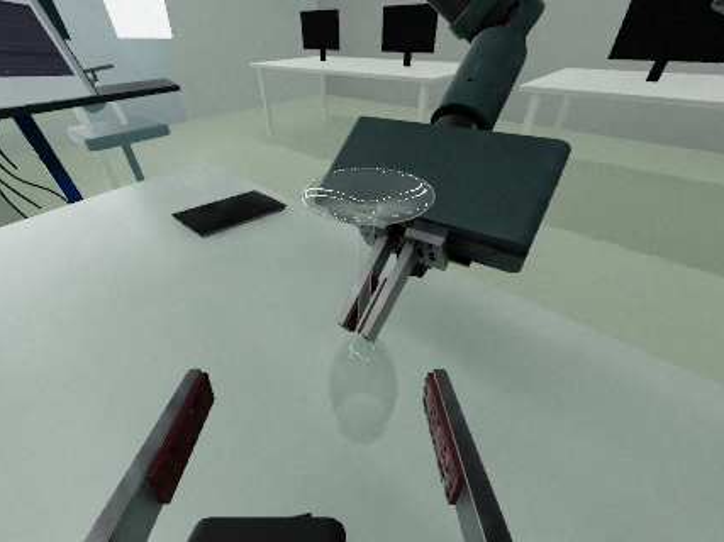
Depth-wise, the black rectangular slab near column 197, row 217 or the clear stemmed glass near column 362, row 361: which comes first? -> The clear stemmed glass.
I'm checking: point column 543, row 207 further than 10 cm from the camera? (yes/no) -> Yes.
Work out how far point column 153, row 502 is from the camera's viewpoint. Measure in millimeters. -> 92 mm.
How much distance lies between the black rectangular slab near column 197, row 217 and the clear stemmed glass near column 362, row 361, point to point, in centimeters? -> 58.2 cm.
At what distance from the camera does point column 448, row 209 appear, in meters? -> 0.198 m.
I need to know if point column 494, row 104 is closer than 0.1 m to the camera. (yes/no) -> No.
